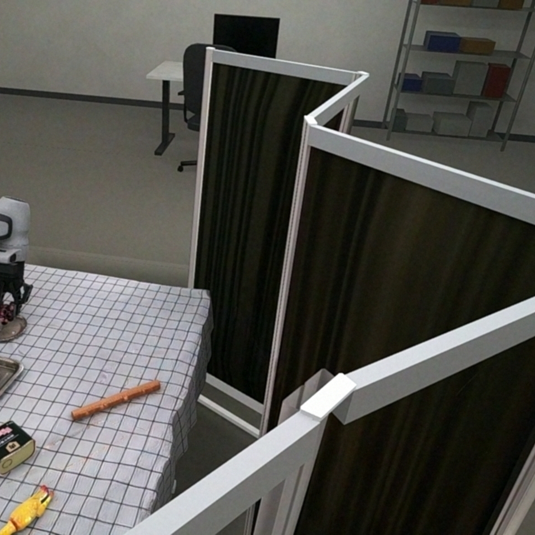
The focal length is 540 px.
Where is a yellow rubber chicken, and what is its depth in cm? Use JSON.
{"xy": [29, 513], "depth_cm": 108.6}
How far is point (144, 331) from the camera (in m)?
1.66
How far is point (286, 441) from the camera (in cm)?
35.2
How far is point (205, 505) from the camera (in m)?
0.31
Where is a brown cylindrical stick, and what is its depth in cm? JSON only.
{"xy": [99, 405], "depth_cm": 134.9}
